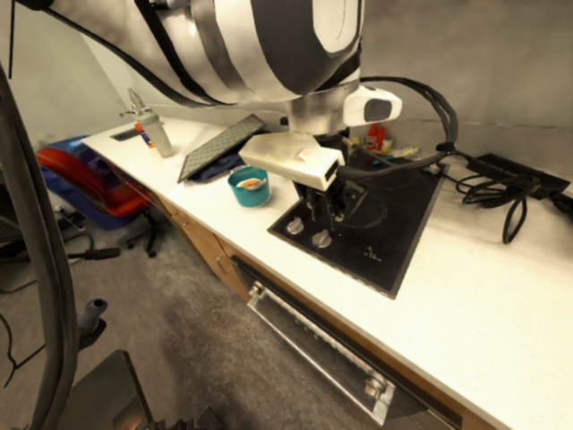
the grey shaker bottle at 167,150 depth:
96.9 centimetres.
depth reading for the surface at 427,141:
61.8 centimetres.
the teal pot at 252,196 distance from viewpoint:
53.2 centimetres.
